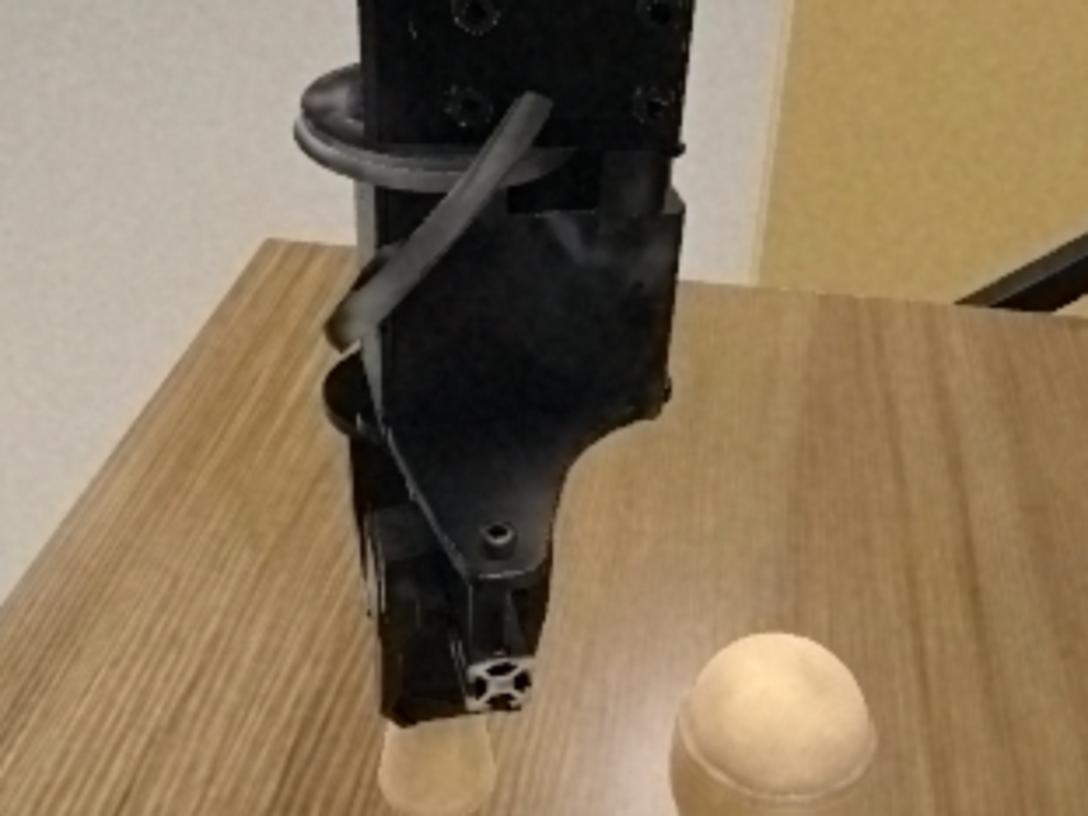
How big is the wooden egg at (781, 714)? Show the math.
True size ≈ 4.0 cm
Edge pixels: (690, 714), (866, 714)
Size in the image = 866 - 690 = 176 px
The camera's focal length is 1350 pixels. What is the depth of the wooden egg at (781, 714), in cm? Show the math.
Depth = focal length · true size / size in the image = 1350 · 4.0 / 176 = 30.7 cm
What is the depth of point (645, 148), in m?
0.184
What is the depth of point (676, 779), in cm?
32.1
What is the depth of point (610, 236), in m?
0.199
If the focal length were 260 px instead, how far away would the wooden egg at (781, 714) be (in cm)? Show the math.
Depth = focal length · true size / size in the image = 260 · 4.0 / 176 = 5.9 cm
